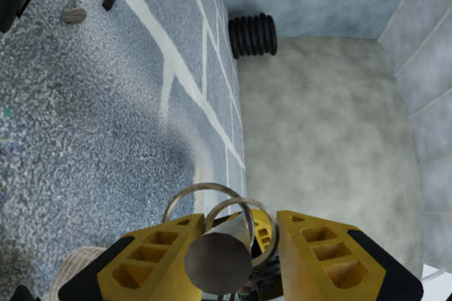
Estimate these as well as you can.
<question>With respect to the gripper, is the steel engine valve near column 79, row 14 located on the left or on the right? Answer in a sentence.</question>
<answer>To bring the tool in line with the steel engine valve near column 79, row 14, nudge it left.</answer>
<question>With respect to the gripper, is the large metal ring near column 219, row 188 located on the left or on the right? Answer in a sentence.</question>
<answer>To bring the tool in line with the large metal ring near column 219, row 188, nudge it left.</answer>
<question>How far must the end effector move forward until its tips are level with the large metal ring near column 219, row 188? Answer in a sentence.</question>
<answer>Along the gripper's pointing direction, the large metal ring near column 219, row 188 lies ahead of the fingertips by 1.5 cm.</answer>
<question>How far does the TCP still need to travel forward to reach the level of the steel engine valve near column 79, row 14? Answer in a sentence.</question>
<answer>Along the tool axis, the steel engine valve near column 79, row 14 sits beyond the tool tip by 15.9 cm.</answer>
